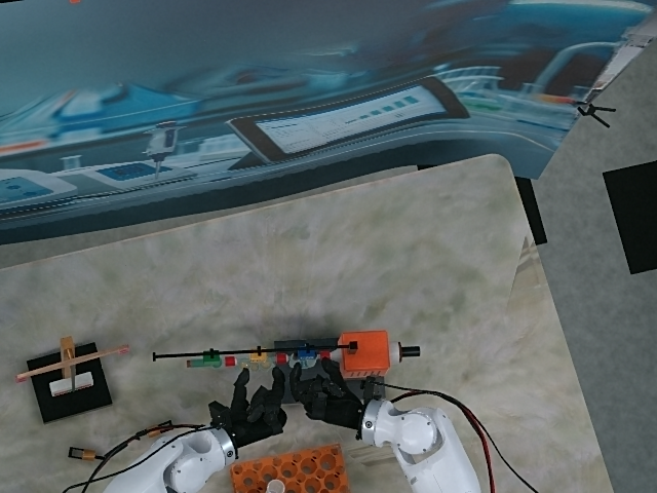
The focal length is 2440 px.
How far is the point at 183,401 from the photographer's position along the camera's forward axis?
4.49 meters

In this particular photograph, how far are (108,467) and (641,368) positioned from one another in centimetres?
142.4

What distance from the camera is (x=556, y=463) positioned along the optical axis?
4.53 m

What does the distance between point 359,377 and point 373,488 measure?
205 mm

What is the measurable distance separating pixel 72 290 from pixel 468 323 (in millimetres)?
743

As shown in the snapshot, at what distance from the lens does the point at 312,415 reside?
4241mm

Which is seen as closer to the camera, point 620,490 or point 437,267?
point 437,267

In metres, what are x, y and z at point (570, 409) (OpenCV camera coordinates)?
(0.452, 0.304, 4.554)

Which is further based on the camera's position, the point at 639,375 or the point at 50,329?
the point at 639,375

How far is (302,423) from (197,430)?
14.33 inches

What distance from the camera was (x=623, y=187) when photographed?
544.7 centimetres

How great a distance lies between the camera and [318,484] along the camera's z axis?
4.47 metres

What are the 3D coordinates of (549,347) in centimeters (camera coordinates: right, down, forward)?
(41.6, 19.0, 458.1)

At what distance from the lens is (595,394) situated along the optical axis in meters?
5.33

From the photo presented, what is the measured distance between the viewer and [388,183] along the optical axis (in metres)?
4.63

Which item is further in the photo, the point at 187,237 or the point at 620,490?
the point at 620,490

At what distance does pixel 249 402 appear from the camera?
4.50 meters
